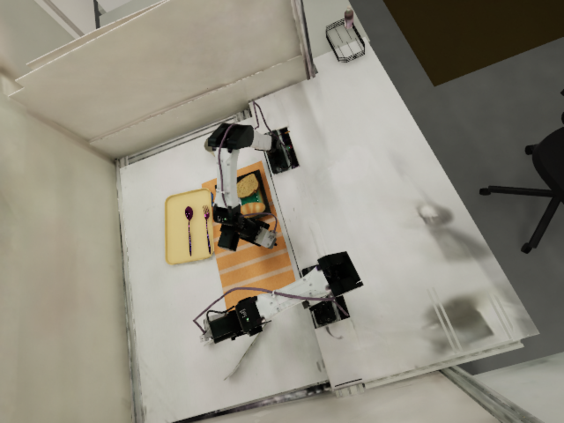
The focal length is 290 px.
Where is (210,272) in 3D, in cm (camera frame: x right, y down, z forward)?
(-28.8, 24.5, 117.9)

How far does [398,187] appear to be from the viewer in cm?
110.3

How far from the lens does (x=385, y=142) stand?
1.164 m

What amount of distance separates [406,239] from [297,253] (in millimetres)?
396

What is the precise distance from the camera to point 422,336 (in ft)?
3.121

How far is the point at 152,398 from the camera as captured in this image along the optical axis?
42.93 inches

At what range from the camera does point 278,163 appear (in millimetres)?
1230

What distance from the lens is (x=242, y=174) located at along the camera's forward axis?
1.269 meters

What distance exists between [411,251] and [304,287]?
0.544 m

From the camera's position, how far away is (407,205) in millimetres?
1077

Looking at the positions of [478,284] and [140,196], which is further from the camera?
[140,196]

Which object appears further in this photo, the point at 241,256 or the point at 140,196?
the point at 140,196

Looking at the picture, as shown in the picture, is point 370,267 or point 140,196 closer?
point 370,267

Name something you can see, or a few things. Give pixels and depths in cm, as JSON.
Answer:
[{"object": "brown bread slice", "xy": [247, 189], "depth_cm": 120.6}, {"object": "yellow tray", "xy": [197, 241], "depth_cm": 122.5}, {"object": "green square plate", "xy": [263, 199], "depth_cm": 119.5}]

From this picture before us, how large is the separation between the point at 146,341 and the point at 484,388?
1.114 meters

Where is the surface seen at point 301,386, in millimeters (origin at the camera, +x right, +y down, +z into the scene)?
(67, 589, 990)

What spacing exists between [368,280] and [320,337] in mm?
260

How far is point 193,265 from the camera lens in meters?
1.204
